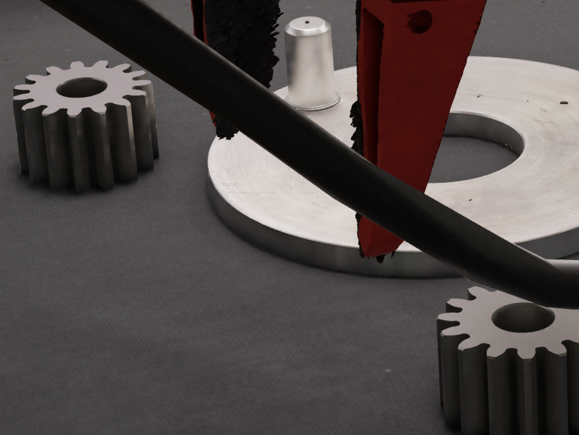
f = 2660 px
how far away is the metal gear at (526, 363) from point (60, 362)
5.3 inches
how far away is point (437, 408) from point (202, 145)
7.1 inches
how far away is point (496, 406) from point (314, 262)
4.5 inches
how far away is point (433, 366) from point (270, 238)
3.3 inches
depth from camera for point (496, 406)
25.3 inches
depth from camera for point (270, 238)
29.5 inches
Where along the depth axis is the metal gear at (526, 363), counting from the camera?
25.0 inches
